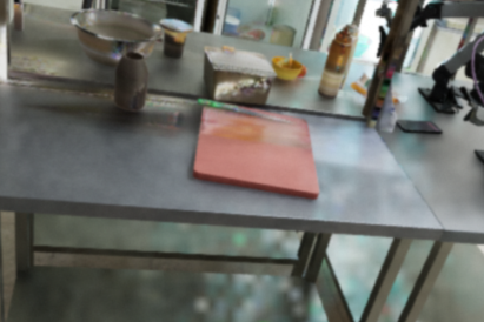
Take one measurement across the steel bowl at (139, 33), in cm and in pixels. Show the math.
Physical span ~ 24.4 cm
Edge pixels: (78, 38), (158, 38)
Span in pixels = 158 - 78 = 80 px
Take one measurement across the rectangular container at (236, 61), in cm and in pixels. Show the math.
Physical span ~ 20.3 cm
Edge pixels: (208, 57), (270, 66)
Span in pixels = sqrt((270 - 208)**2 + (66 - 57)**2) = 63 px
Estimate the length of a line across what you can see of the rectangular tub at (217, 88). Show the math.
Physical span ~ 22.0 cm
Edge pixels: (203, 73), (267, 97)
Span in pixels = sqrt((267 - 203)**2 + (97 - 73)**2) = 68 px
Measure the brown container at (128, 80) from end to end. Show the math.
Physical span ~ 16.2 cm
Edge pixels: (131, 52), (131, 110)
Span in pixels = 110 - 52 = 58 px
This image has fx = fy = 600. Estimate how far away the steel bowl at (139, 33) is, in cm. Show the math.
Distance from the camera = focal length * physical span / span in pixels = 600 * 24.4 / 80 = 183.0 cm
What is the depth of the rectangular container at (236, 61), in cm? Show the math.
Distance from the camera = focal length * physical span / span in pixels = 600 * 20.3 / 63 = 193.3 cm
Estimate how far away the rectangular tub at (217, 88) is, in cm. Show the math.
Distance from the camera = focal length * physical span / span in pixels = 600 * 22.0 / 68 = 194.1 cm
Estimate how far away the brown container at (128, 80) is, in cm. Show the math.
Distance from the camera = focal length * physical span / span in pixels = 600 * 16.2 / 58 = 167.6 cm
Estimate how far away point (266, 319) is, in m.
2.106
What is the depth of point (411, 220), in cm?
157.6
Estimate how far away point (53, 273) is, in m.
2.042
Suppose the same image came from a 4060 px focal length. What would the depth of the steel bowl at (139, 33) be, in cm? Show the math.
Distance from the camera = focal length * physical span / span in pixels = 4060 * 24.4 / 80 = 1238.3 cm
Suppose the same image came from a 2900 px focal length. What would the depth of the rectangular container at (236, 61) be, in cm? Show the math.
Distance from the camera = focal length * physical span / span in pixels = 2900 * 20.3 / 63 = 934.4 cm
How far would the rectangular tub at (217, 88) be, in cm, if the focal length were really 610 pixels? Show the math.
Distance from the camera = focal length * physical span / span in pixels = 610 * 22.0 / 68 = 197.4 cm
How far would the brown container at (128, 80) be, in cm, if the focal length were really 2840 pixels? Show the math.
Distance from the camera = focal length * physical span / span in pixels = 2840 * 16.2 / 58 = 793.2 cm
